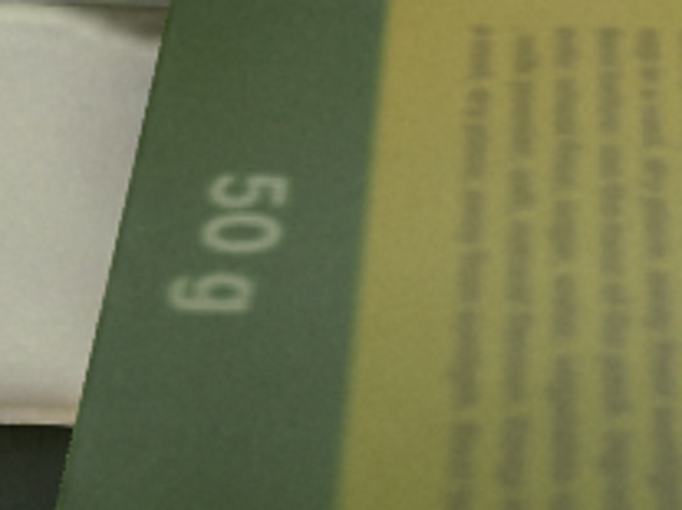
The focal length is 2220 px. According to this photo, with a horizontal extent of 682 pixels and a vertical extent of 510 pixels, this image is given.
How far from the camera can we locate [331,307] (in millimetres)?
127

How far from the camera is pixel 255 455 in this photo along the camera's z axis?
119 mm

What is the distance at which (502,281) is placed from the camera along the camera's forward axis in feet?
0.420

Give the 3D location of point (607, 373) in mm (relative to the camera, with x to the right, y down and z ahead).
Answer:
(15, 7, 122)

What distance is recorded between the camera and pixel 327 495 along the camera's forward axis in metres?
0.116

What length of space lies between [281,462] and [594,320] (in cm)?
2.0

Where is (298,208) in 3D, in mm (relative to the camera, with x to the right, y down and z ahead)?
(-3, -3, 134)

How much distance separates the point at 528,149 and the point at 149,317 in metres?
0.026

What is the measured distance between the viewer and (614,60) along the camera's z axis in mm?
143

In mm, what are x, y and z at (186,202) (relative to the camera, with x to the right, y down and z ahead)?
(-9, -3, 135)

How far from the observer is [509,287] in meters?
0.127

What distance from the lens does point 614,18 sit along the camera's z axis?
0.147m

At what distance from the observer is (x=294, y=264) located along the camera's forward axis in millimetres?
130

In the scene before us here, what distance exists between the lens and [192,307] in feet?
0.420
